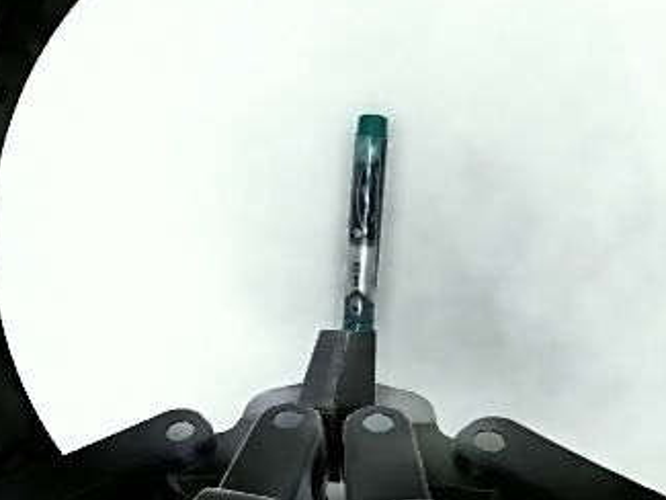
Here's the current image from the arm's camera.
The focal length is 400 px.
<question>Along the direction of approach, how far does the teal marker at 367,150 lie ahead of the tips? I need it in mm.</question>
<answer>about 75mm</answer>
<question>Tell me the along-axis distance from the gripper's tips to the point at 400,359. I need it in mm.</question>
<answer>about 90mm</answer>
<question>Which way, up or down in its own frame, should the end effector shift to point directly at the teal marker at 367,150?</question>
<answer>up</answer>
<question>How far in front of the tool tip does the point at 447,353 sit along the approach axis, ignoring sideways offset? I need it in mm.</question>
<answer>about 89mm</answer>
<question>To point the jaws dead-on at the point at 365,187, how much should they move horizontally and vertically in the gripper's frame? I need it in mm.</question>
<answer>2mm right; 43mm up</answer>
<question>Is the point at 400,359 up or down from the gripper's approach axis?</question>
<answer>down</answer>
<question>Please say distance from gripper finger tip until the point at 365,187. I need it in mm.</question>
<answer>about 86mm</answer>
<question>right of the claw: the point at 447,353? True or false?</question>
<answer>true</answer>
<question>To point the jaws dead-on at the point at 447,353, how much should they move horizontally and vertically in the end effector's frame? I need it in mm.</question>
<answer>45mm right; 46mm down</answer>
